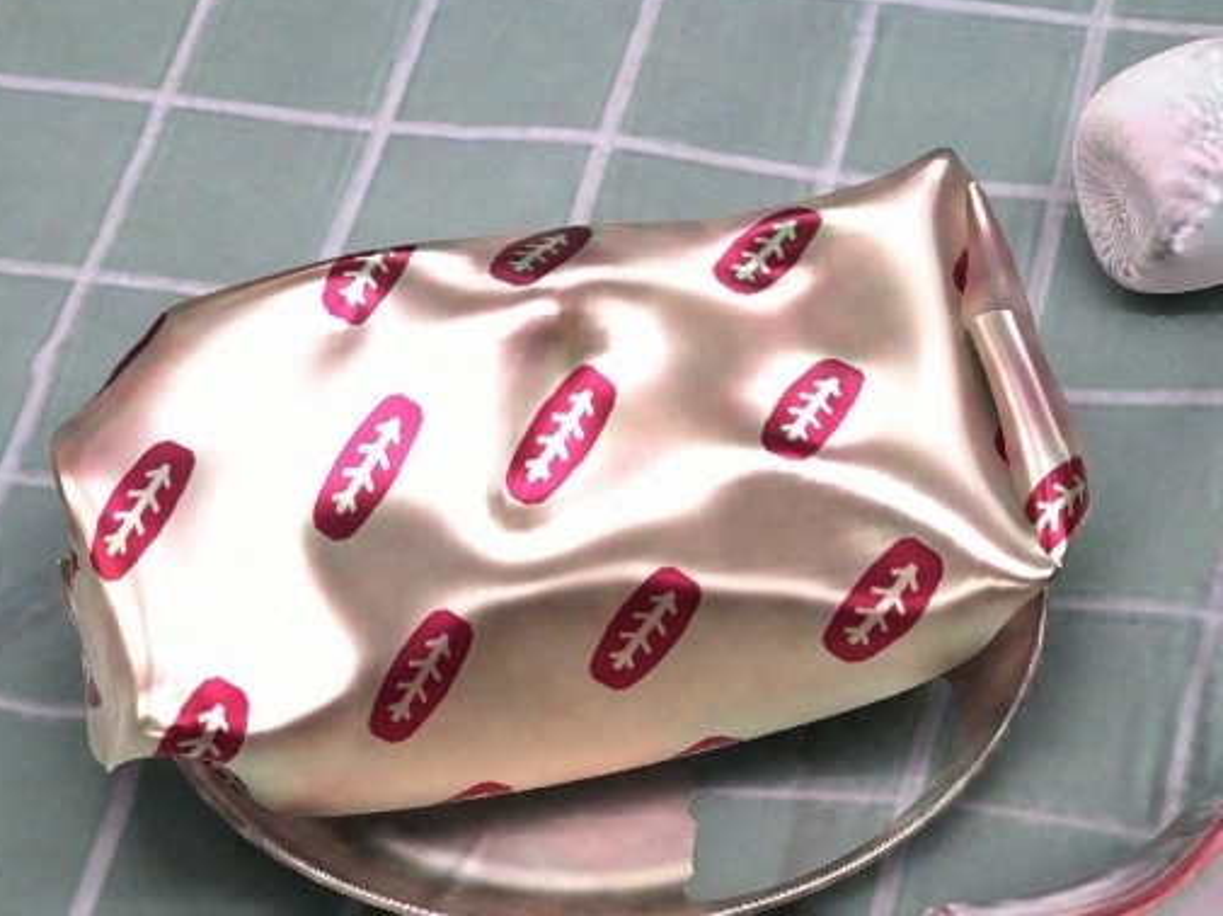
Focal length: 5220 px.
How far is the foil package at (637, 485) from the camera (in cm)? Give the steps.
Real size ~ 14.8 cm
Edges: (60, 589), (1070, 408)
Size in pixels = sqrt((1070 - 60)**2 + (589 - 408)**2) = 1026 px
Distance from the camera = focal length * real size / size in pixels = 5220 * 14.8 / 1026 = 75.3 cm
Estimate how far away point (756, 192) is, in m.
0.87
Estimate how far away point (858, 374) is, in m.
0.76
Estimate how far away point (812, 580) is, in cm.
74.8
